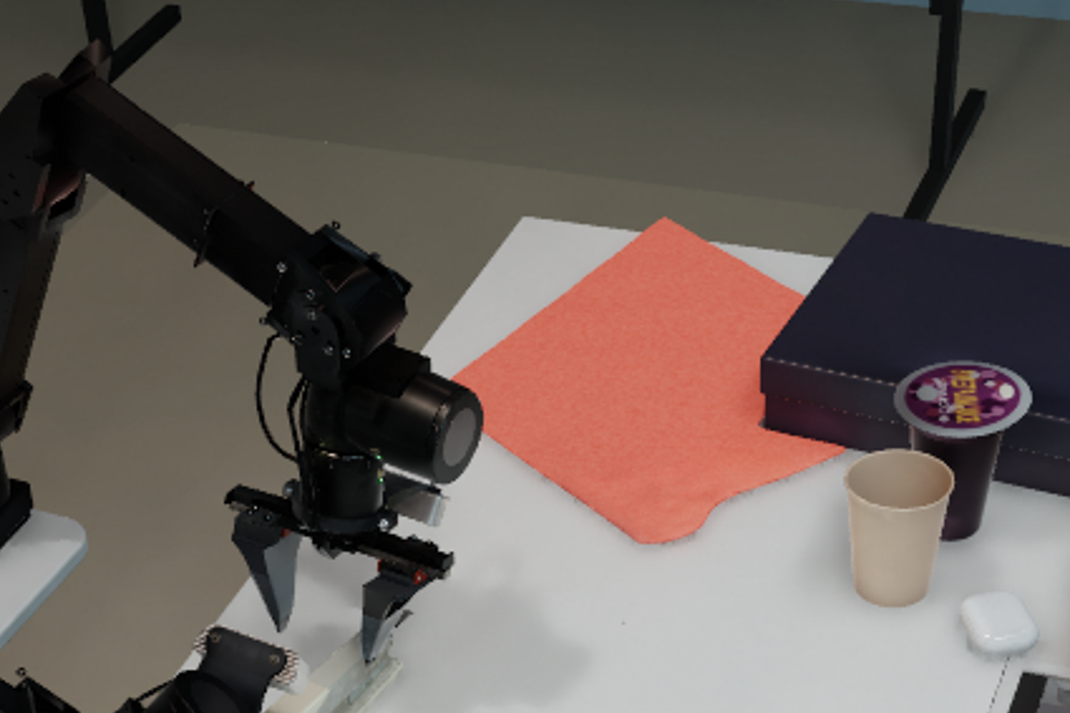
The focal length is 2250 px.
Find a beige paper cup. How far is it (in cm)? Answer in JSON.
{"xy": [900, 500], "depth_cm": 163.0}
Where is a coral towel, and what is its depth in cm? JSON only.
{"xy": [645, 376], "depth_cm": 187.1}
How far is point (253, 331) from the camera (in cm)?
343.8
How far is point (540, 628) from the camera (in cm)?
164.3
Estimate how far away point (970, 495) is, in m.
1.640
